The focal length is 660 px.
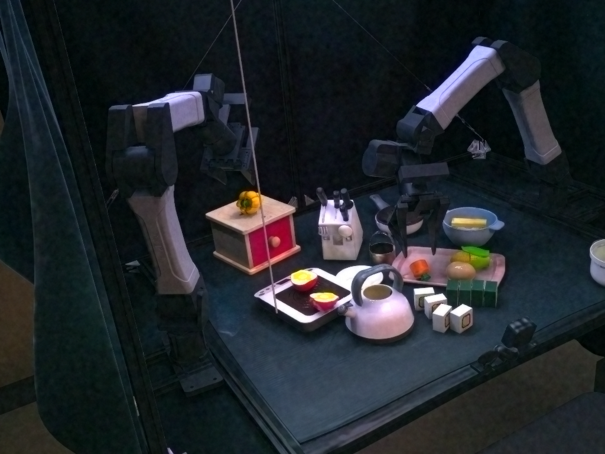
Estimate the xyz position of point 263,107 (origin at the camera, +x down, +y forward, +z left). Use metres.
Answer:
(-0.286, 1.588, 0.094)

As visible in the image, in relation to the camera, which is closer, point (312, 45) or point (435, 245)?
point (435, 245)

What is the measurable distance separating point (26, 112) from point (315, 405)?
0.71 meters

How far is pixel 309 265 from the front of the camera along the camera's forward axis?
4.836ft

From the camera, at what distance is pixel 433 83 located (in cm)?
181.0

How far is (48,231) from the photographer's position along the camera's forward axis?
565mm

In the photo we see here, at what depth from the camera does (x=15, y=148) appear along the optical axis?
1.07 meters

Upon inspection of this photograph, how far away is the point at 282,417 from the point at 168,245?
0.33 meters

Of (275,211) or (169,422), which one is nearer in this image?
(169,422)

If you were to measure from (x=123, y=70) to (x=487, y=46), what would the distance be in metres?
0.76

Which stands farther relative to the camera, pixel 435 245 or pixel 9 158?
pixel 435 245

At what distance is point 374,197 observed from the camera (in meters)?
1.67

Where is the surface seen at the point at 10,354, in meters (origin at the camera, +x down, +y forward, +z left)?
(0.438, 2.276, 0.998)

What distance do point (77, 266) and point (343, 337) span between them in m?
0.67

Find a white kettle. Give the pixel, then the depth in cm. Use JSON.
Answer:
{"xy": [380, 302], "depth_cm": 117.9}

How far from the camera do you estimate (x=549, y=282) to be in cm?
130.4

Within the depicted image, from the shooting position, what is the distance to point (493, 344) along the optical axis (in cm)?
114.8

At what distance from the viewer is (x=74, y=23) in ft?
4.35
